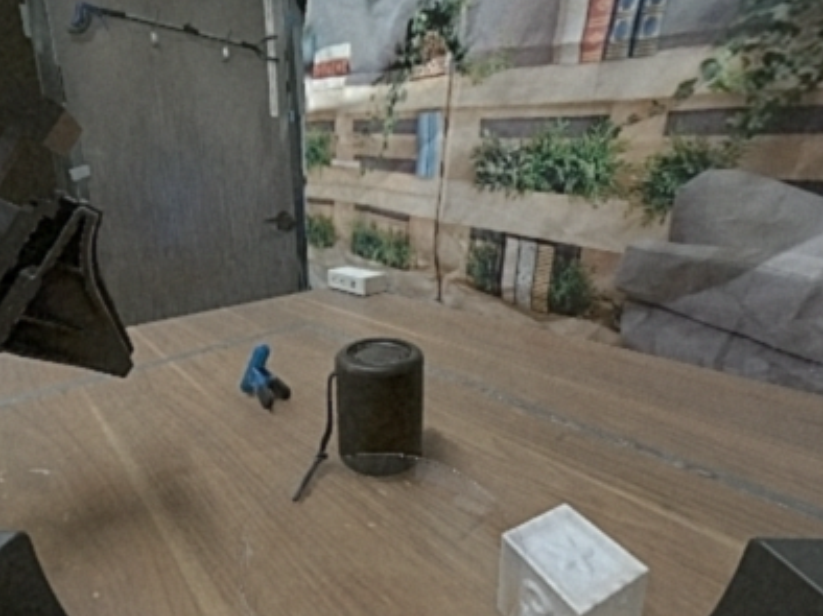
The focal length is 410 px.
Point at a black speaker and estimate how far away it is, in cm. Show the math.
Position in the image: (397, 389)
Opposite edges: (326, 400), (423, 400)
Size in the image = 423 - 326 = 97 px
Real size ≈ 8.5 cm
Distance = focal length · real size / size in the image = 410 · 8.5 / 97 = 35.9 cm
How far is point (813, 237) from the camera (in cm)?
49.1
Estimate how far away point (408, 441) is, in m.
0.357
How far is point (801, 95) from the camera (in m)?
0.457
